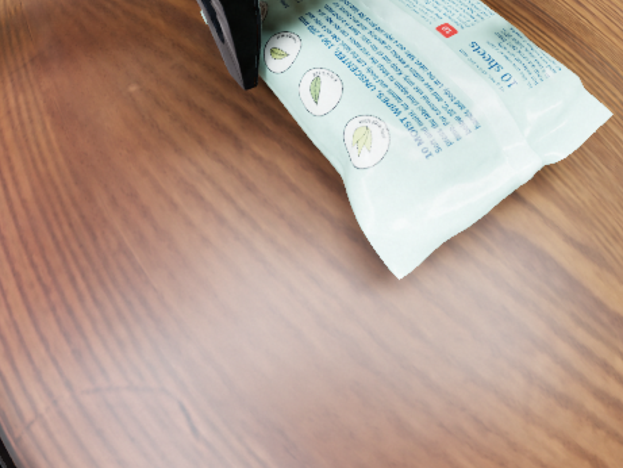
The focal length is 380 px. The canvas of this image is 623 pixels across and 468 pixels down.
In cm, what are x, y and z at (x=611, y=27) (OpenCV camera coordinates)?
(15.7, -10.7, 13.3)

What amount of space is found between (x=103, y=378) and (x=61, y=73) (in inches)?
5.27

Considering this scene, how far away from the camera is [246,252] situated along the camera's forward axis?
112mm

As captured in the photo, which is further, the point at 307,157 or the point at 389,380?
the point at 307,157

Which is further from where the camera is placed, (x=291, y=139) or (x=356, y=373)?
(x=291, y=139)

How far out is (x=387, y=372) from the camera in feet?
0.33

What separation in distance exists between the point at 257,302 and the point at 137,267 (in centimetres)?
4.1

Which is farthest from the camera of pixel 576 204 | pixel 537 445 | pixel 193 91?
pixel 193 91

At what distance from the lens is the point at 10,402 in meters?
0.10

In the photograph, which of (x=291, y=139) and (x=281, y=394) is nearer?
(x=281, y=394)

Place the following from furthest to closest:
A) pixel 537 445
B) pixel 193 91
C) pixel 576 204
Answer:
pixel 193 91
pixel 576 204
pixel 537 445

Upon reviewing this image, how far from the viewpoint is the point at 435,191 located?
8.3 cm

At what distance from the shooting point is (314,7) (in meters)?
0.10

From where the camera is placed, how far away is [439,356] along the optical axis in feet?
0.33

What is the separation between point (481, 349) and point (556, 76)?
8.1cm

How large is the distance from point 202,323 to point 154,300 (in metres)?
0.02

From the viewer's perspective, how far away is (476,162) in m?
0.08

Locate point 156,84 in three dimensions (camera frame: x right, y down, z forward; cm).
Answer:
(-6.2, -5.7, 13.3)

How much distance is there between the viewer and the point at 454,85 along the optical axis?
82mm

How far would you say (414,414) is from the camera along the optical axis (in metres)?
0.10

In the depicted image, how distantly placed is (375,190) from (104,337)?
0.308ft

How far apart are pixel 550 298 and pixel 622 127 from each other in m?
0.09

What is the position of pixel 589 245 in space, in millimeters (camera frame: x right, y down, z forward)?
(94, 6, 104)
